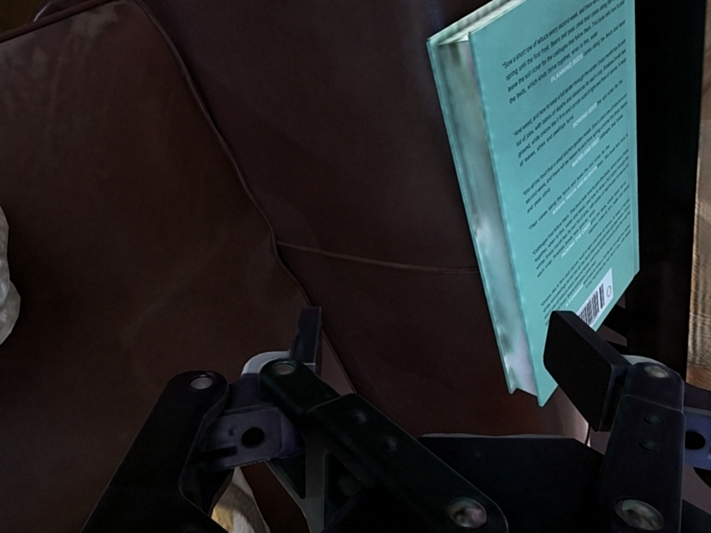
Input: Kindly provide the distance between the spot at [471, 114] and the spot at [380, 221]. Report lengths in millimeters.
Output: 119
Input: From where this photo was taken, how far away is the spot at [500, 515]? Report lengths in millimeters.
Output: 72
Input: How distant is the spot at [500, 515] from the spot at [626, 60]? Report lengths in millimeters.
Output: 314
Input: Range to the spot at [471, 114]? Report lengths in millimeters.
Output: 226
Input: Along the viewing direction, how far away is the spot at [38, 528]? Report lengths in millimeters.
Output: 298
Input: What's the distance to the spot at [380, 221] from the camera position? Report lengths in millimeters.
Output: 331
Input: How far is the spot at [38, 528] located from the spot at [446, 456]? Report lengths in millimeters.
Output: 322
